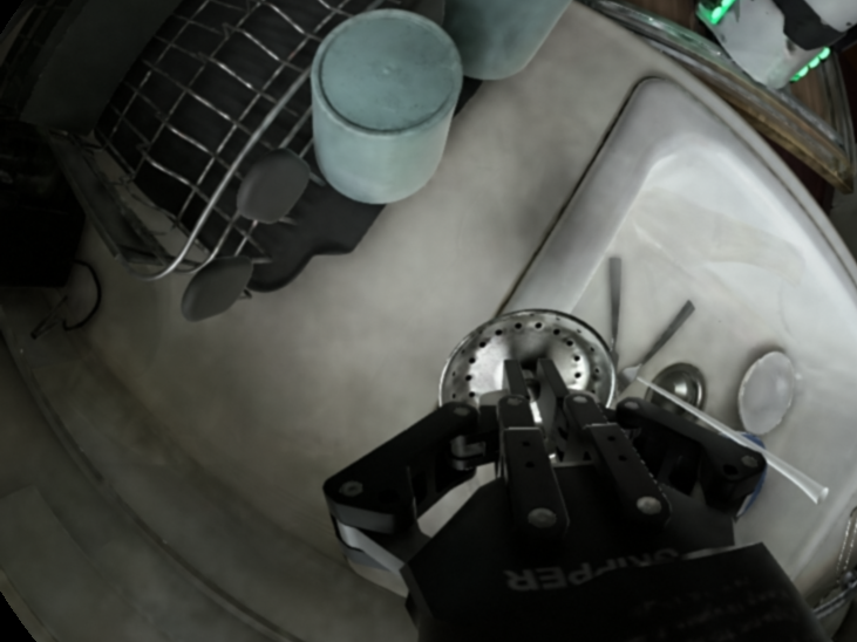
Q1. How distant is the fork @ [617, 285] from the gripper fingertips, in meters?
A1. Around 0.332 meters to the fork @ [617, 285].

